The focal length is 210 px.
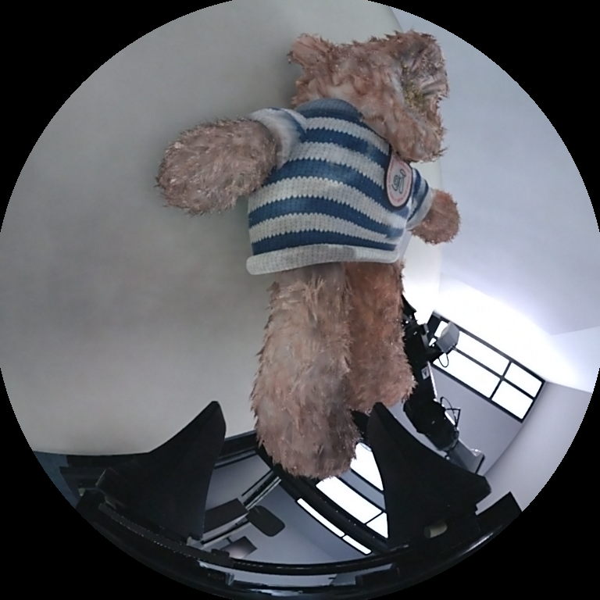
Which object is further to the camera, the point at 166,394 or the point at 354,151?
the point at 166,394

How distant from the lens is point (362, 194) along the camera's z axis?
0.273 feet

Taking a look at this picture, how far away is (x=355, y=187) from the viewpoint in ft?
0.264

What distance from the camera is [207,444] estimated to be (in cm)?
7.4

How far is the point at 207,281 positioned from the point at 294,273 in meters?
0.068

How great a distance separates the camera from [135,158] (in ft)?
0.229

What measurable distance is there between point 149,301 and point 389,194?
153 mm

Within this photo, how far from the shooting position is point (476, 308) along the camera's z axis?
121.9 cm

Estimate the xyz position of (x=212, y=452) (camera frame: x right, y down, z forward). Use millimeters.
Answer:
(-42, 74, 78)

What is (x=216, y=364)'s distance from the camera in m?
0.180

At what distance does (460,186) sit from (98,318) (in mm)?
745

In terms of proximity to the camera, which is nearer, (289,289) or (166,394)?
(289,289)

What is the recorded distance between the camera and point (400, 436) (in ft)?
0.219

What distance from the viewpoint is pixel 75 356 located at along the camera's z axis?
8.0cm

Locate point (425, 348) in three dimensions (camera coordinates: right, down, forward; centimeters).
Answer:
(18.4, 7.2, 26.8)

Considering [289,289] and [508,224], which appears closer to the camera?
[289,289]

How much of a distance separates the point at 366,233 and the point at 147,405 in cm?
21.4
